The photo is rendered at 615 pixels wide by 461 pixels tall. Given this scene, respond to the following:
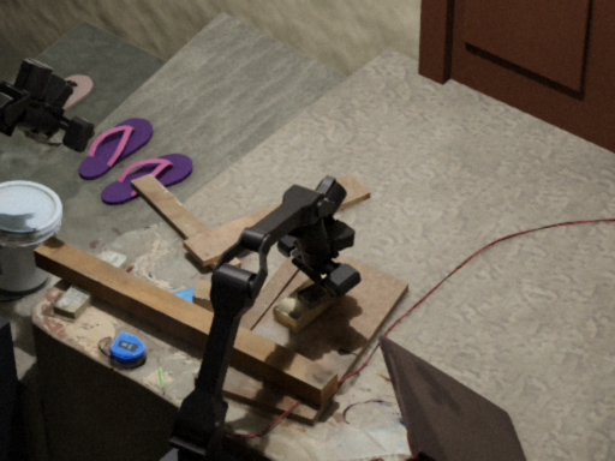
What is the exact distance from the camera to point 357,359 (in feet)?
12.53

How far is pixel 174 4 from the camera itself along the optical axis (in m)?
5.06

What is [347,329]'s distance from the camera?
3.87 meters

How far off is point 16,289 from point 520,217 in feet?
3.53

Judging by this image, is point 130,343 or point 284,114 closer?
point 130,343

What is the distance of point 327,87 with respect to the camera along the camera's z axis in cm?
474.1

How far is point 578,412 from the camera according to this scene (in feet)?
12.22

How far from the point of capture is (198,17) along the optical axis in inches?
197.93

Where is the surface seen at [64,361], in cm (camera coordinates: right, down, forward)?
(-47.7, 25.8, 391.2)

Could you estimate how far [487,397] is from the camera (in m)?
3.75

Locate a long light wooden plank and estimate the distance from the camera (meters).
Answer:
(190,327), 3.813 meters

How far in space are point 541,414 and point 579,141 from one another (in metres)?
0.85

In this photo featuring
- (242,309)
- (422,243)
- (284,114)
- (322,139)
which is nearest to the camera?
(242,309)

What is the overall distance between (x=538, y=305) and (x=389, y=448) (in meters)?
0.49

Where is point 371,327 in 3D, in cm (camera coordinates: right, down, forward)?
(12.5, 18.8, 387.4)

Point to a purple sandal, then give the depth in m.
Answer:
(95,162), 4.533 m

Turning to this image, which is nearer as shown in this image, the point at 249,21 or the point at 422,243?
the point at 422,243

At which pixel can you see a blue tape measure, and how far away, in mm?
(120, 349), 3811 mm

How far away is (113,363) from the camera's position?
3826 millimetres

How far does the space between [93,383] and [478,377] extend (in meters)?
0.75
